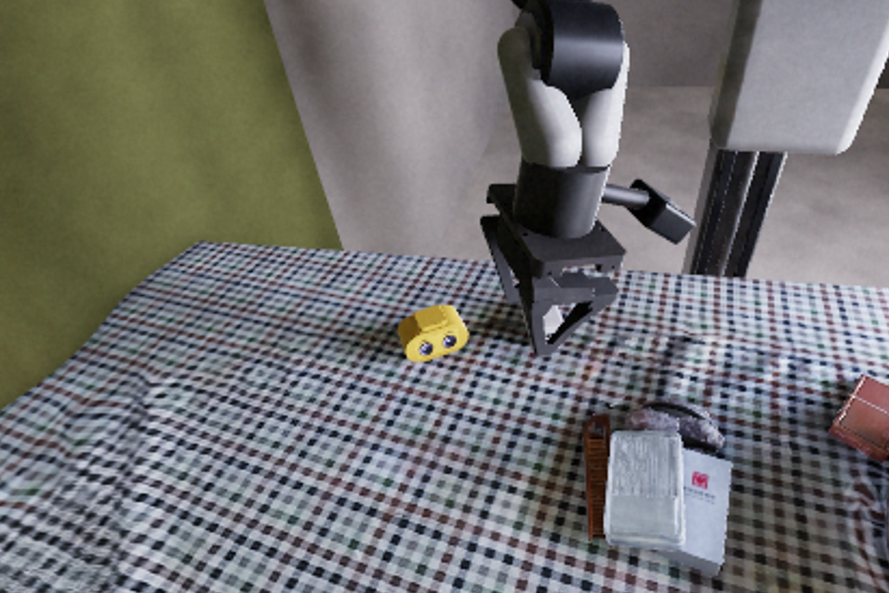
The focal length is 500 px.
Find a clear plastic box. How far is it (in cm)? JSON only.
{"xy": [647, 494], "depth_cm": 35.3}
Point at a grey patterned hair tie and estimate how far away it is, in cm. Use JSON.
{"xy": [697, 425], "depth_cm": 40.9}
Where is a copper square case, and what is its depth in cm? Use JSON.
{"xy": [879, 420], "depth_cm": 41.6}
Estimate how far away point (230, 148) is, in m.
0.760
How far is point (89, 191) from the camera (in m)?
0.558
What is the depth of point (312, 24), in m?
1.037
